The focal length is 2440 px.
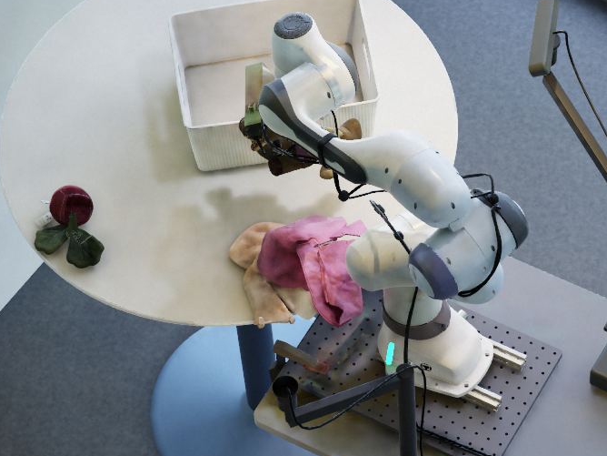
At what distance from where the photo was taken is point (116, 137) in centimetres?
481.3

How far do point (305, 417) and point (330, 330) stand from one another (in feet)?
1.919

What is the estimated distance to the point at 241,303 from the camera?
15.016ft

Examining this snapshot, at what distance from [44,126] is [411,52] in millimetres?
747

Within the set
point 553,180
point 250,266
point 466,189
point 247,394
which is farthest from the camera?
point 553,180

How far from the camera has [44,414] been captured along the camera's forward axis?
18.792 ft

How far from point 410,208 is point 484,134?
2.077 metres

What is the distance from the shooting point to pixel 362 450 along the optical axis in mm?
4616

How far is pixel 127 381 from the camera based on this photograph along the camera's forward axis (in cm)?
576.7

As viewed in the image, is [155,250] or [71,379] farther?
[71,379]

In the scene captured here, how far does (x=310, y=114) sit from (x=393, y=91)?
67.1cm

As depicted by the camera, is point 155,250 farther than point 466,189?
Yes

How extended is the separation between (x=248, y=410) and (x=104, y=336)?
0.425m

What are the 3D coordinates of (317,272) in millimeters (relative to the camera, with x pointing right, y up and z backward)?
(26, -82, -4491)

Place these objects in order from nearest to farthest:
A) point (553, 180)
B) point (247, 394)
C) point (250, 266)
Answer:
point (250, 266), point (247, 394), point (553, 180)

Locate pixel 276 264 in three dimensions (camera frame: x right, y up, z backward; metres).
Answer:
(-0.050, -0.068, -4.545)

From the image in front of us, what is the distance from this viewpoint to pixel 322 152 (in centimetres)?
413.6

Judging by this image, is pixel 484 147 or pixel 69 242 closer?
pixel 69 242

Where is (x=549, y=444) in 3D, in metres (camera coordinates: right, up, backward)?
(0.464, -0.408, -4.603)

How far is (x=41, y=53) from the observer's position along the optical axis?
4945 mm

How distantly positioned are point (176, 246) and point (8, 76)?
922mm

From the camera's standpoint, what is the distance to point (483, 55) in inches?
246.54

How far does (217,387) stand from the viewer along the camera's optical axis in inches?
225.36
